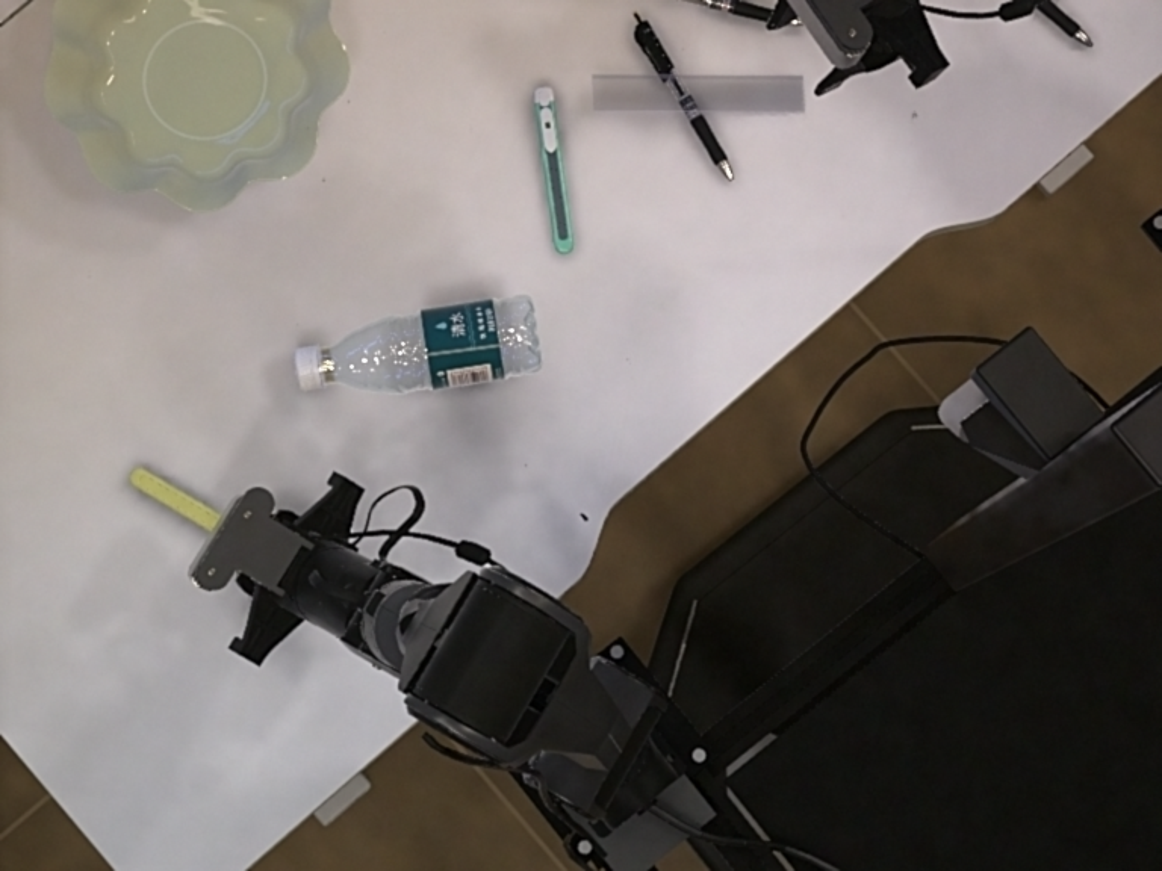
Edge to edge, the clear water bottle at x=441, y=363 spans 0.06 m.
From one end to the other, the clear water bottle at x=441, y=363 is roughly 0.16 m.
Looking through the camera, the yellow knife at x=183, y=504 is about 1.91 m away.
